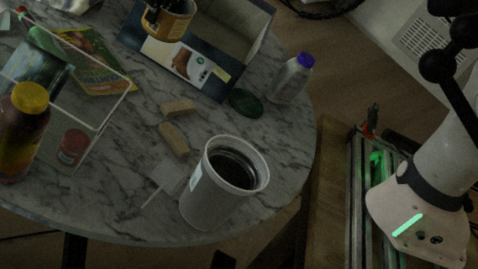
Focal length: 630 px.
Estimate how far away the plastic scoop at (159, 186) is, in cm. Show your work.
Physical size ≈ 9.8 cm
Edges: (141, 208), (177, 166)
Apparent size = √((177 - 141)² + (208 - 166)²) = 55 px
Distance = focal length · physical size / apparent size = 630 · 9.8 / 55 = 112.3 cm
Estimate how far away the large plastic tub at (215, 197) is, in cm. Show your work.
Physical size ≈ 16.5 cm
Edges: (180, 212), (254, 148)
Apparent size = √((254 - 180)² + (212 - 148)²) = 98 px
Distance = focal length · physical size / apparent size = 630 · 16.5 / 98 = 106.1 cm
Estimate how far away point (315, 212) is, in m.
1.267
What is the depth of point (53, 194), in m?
0.991
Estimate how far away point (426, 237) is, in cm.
121.3
